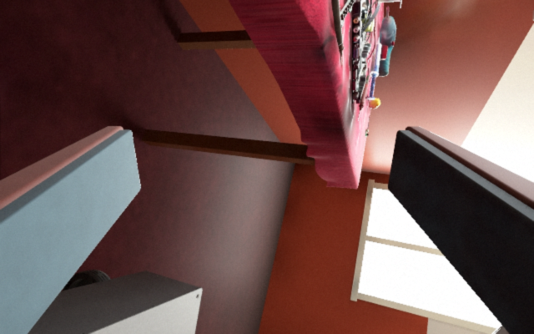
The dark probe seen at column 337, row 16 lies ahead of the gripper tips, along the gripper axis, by 0.30 meters.
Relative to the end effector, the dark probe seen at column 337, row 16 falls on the right.
